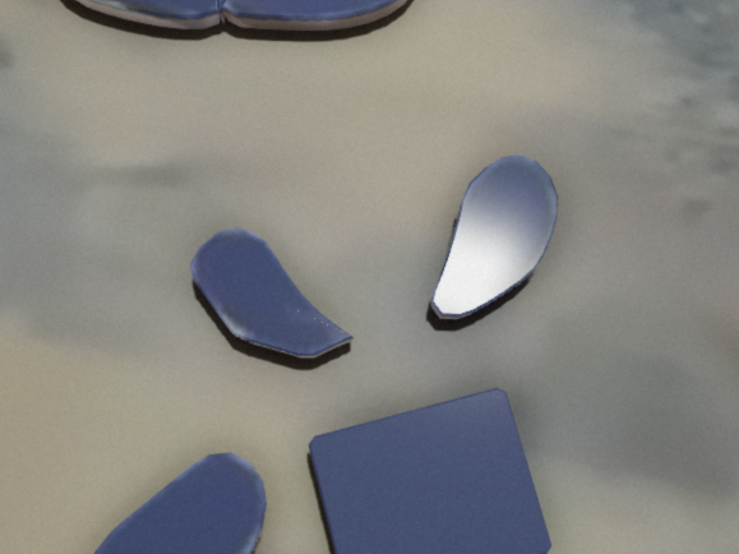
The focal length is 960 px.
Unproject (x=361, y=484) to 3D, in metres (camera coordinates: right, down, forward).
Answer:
(-0.001, 0.022, 0.100)

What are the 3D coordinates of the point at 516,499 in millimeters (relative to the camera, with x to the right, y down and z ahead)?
(15, 23, 100)

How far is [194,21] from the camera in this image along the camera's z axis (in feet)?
0.375

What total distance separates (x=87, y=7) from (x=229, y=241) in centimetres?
3.6

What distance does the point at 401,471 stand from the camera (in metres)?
0.101

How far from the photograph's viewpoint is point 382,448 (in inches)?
3.99

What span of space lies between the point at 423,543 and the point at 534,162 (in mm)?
44

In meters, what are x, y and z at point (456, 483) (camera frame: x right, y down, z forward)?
(0.009, 0.022, 0.101)

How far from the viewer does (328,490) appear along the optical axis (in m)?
0.100

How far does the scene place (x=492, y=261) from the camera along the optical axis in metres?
0.106

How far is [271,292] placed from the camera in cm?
10.5

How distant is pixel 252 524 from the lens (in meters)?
0.099

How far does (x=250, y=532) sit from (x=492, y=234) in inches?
1.63

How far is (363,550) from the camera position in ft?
0.324

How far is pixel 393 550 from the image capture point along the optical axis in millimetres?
99

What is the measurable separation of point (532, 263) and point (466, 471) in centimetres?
2.4
